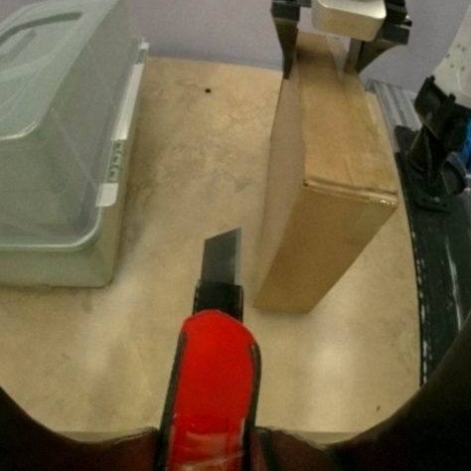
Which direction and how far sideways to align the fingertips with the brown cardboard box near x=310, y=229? 6.6 cm right
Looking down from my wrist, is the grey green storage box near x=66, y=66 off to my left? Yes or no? yes
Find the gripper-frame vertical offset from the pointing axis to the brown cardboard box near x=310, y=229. 5.0 cm up
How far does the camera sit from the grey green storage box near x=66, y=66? 21.6 cm
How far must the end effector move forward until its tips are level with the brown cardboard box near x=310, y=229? 10.6 cm
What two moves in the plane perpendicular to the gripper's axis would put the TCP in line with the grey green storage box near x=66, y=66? 11.0 cm left; 17.1 cm up
